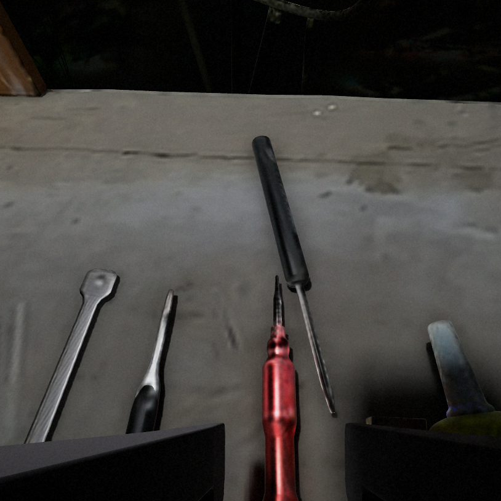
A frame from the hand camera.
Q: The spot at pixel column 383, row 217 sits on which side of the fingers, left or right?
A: Right.
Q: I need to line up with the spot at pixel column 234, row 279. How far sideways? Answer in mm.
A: Left: 17 millimetres.
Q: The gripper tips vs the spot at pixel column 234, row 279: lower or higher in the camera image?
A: Lower.
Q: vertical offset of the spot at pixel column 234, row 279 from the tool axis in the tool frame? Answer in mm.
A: Up: 36 millimetres.
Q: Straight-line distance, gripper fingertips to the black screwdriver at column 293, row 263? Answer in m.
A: Approx. 0.064 metres.
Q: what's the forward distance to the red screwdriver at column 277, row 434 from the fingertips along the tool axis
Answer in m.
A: Approx. 0.021 metres.
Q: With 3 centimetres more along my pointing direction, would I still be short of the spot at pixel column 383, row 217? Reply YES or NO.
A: YES.
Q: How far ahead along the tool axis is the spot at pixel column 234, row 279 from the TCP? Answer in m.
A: Approx. 0.054 metres.
